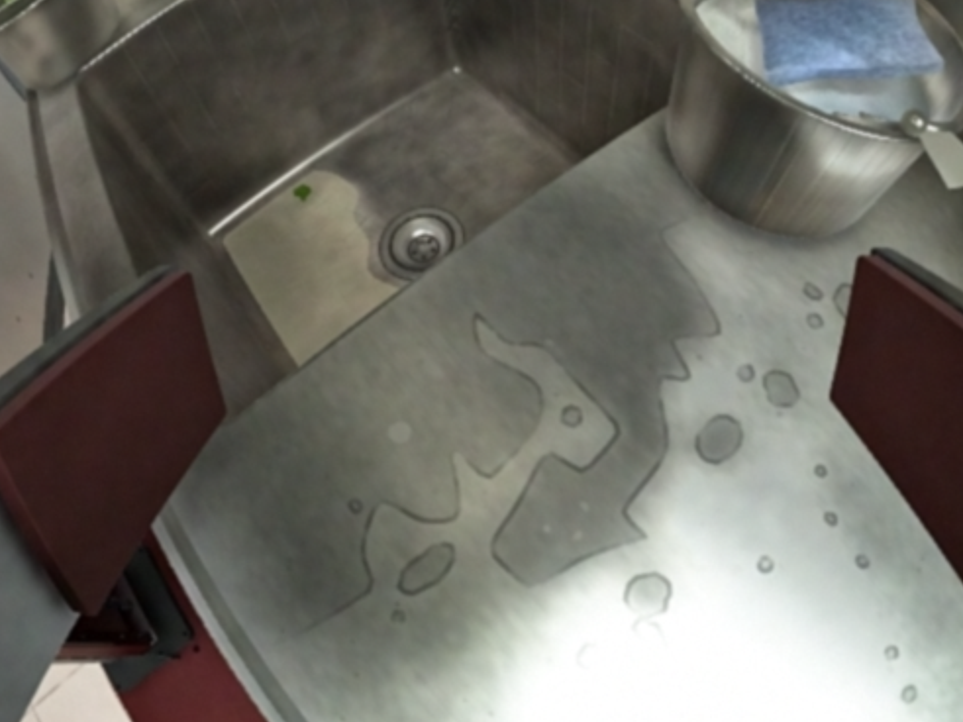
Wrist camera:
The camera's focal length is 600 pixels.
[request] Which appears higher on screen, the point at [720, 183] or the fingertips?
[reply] The point at [720, 183].
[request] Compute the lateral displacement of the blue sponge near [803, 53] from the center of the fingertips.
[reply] 153 mm to the right.
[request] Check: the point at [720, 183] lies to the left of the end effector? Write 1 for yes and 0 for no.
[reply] 0
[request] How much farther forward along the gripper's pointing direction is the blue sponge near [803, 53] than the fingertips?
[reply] About 250 mm.
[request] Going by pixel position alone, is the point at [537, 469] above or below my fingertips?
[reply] Below.
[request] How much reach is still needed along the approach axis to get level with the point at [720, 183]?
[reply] About 283 mm.
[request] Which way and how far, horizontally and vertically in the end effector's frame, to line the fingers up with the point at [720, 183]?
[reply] 119 mm to the right, 34 mm down.
